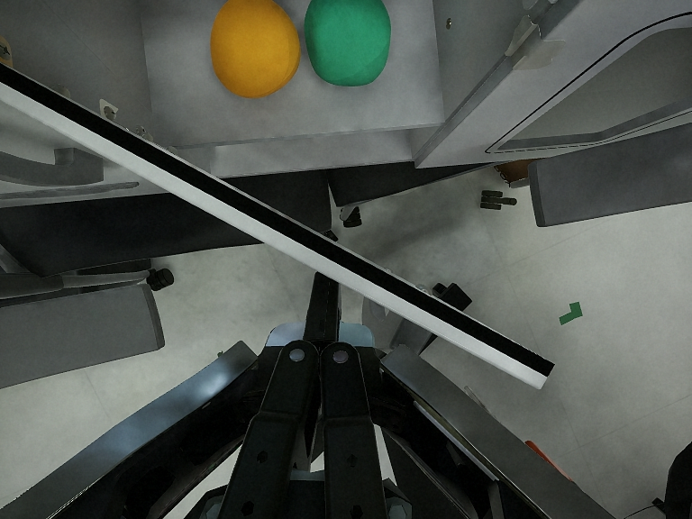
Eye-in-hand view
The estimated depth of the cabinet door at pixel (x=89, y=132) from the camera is 3.5 inches.
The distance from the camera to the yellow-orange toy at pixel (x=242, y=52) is 8.0 inches.
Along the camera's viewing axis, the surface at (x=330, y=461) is 2.6 inches out.
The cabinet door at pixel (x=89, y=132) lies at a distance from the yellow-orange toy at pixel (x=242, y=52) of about 6.0 inches.
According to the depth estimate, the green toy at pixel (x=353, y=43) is 8.3 inches from the camera.
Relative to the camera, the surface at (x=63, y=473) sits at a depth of 2.7 inches.
